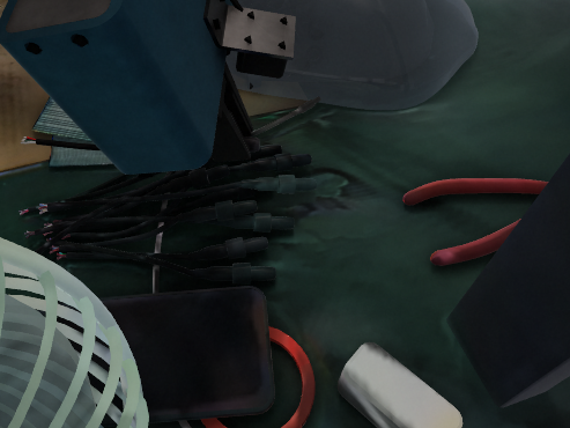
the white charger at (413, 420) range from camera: 28.1 cm
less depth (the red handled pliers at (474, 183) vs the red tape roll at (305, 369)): the red tape roll
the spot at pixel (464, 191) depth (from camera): 40.2 cm
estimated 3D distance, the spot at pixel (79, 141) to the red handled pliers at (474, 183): 31.9 cm
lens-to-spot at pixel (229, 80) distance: 28.3 cm
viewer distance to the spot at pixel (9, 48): 15.4 cm
